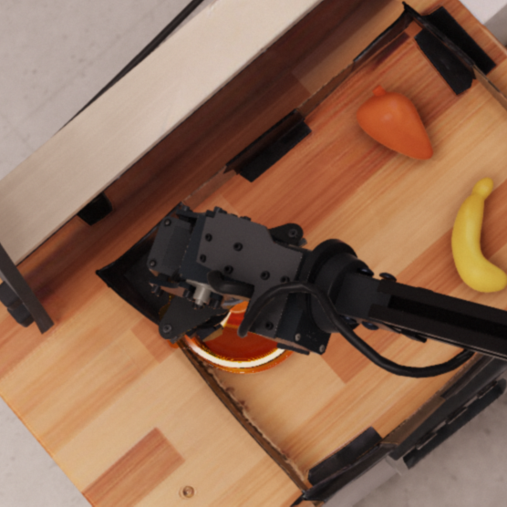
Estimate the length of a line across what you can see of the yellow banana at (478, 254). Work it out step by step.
True size ≈ 6.1 cm
Opposite edges: (469, 196), (484, 291)
Size in pixels = √((484 - 469)² + (291 - 196)²) = 96 px
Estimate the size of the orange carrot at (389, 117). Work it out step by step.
True size ≈ 5.3 cm
Opposite edges: (366, 99), (432, 151)
Size in pixels = √((432 - 366)² + (151 - 99)²) = 84 px
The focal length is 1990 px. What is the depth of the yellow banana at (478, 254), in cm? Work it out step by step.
Depth = focal length × true size / size in pixels = 1990 × 6.1 / 96 = 126.4 cm
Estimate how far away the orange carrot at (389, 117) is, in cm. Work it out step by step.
Depth = focal length × true size / size in pixels = 1990 × 5.3 / 84 = 125.6 cm
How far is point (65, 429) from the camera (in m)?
1.266
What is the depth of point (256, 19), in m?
1.167
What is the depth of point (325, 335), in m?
0.990
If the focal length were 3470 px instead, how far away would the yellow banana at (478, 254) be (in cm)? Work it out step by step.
Depth = focal length × true size / size in pixels = 3470 × 6.1 / 96 = 220.5 cm
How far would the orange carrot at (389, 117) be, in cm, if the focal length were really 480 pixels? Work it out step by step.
Depth = focal length × true size / size in pixels = 480 × 5.3 / 84 = 30.3 cm
